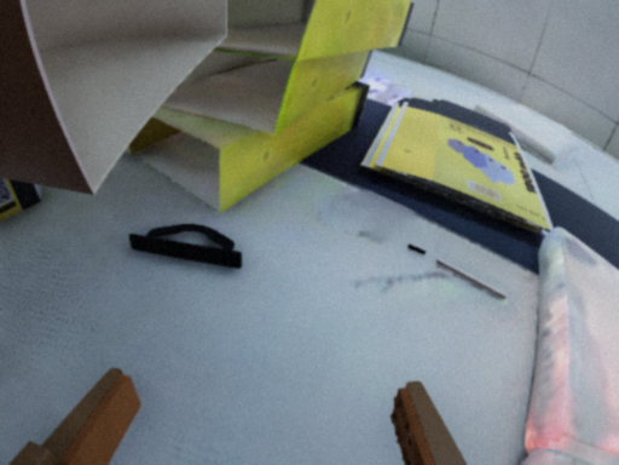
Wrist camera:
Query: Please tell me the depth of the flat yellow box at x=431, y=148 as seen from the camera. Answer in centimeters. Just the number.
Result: 25.4
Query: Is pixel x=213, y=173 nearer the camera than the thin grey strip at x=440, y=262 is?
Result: No
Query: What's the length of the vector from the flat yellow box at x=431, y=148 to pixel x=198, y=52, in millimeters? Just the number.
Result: 244
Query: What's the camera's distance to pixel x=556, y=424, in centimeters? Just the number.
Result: 8.3
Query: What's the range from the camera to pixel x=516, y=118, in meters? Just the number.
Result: 0.408
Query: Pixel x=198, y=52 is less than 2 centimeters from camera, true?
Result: No
